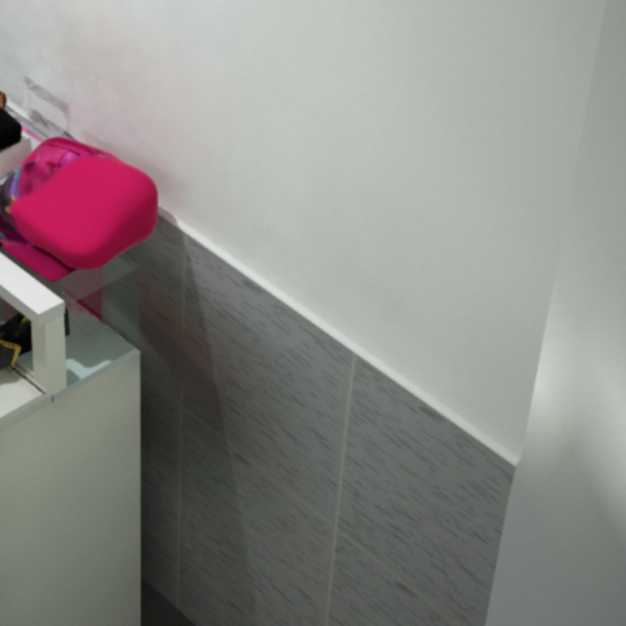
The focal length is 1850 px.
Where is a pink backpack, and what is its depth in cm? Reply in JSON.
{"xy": [60, 196], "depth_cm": 357.4}
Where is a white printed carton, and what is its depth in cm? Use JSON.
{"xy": [1, 167], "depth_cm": 368.5}
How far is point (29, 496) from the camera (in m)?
3.716
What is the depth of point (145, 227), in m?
3.560
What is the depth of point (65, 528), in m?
3.861
